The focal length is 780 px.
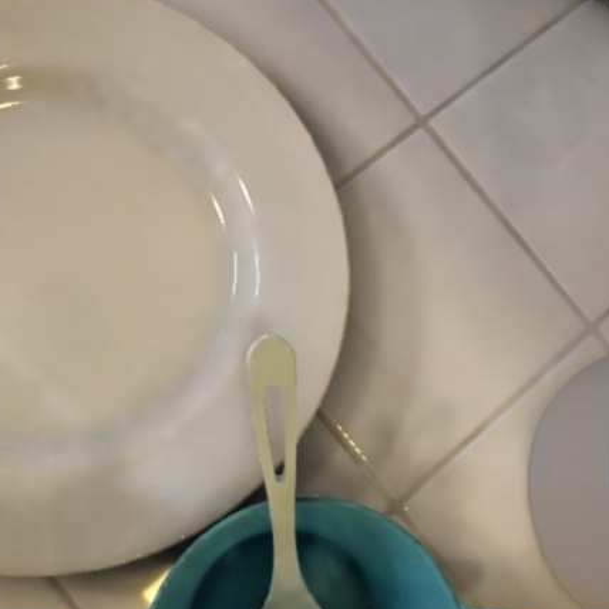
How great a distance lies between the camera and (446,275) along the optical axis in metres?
0.318

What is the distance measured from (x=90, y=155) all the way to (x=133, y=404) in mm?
95

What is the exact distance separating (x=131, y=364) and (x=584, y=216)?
197 mm

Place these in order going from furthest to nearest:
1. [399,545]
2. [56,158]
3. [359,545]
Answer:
[56,158] → [359,545] → [399,545]

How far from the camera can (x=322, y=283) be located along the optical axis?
0.287m

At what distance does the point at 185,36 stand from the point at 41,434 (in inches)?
6.09

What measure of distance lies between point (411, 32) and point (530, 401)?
0.164 m

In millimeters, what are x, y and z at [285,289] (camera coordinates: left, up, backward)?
(7, 5, -288)

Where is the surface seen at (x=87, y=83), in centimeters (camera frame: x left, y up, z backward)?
(8.1, 8.3, -29.7)

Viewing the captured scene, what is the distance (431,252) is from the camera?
319 mm

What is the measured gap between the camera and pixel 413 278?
0.316m

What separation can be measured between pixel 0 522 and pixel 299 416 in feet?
0.344

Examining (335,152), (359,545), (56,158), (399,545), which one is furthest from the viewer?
(335,152)

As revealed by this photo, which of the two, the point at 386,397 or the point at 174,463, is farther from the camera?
the point at 386,397

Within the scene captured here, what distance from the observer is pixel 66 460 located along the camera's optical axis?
27.0 centimetres

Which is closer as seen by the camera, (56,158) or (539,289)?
(56,158)

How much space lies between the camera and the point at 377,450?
301 mm

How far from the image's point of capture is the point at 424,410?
307mm

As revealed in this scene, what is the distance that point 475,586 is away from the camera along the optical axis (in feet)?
0.975

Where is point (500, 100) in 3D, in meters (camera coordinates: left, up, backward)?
(-0.084, 0.087, -0.337)

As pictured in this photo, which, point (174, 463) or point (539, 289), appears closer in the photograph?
point (174, 463)

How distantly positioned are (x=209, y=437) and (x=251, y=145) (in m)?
0.109

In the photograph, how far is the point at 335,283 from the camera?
28.6 centimetres
